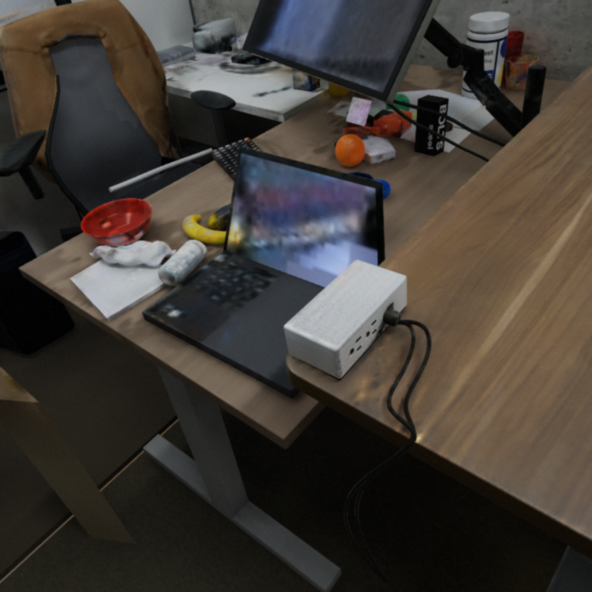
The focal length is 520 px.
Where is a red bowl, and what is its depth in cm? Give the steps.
Pixel: (134, 213)
Edge pixels: (81, 222), (150, 222)
Apparent size = 150 - 81 = 69 px
Actual size ≈ 15.0 cm
Distance from the camera = focal length * actual size / apparent size = 520 * 15.0 / 69 = 113.0 cm
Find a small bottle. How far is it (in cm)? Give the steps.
Pixel: (172, 277)
Edge pixels: (174, 254), (191, 271)
Apparent size = sqrt((191 - 174)^2 + (271 - 254)^2) = 24 px
Actual size ≈ 4.6 cm
Distance from the camera = focal length * actual size / apparent size = 520 * 4.6 / 24 = 99.7 cm
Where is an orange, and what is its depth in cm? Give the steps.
Pixel: (350, 143)
Edge pixels: (350, 134), (350, 166)
Apparent size = 166 - 134 = 32 px
Actual size ≈ 7.5 cm
Distance from the camera = focal length * actual size / apparent size = 520 * 7.5 / 32 = 121.9 cm
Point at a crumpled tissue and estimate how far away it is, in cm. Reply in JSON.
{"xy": [136, 253], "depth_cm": 101.1}
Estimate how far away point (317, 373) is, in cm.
54.8
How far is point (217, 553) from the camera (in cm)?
131.4
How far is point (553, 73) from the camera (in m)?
1.591
